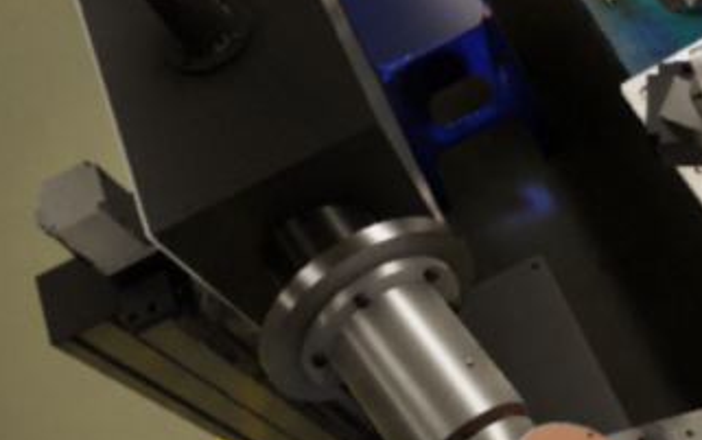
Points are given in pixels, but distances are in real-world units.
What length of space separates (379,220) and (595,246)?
141.1cm

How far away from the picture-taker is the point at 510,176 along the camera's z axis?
227.2 cm

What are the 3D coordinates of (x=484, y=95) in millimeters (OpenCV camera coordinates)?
(320, -297, 2398)

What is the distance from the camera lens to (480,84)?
2.42 metres

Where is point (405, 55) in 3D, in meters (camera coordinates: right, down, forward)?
(0.107, -0.308, 1.928)

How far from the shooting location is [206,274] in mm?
787

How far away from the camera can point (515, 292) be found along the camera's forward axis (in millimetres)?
1721

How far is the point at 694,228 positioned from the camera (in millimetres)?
2059

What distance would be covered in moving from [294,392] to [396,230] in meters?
0.16

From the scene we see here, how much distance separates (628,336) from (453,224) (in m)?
0.48

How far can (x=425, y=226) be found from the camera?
27.93 inches

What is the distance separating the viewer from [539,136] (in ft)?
7.20

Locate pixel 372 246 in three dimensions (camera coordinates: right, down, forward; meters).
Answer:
(0.016, 0.018, 0.685)

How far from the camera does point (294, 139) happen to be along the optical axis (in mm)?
726

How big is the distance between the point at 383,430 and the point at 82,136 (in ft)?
7.29

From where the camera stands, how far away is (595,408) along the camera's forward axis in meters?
1.58
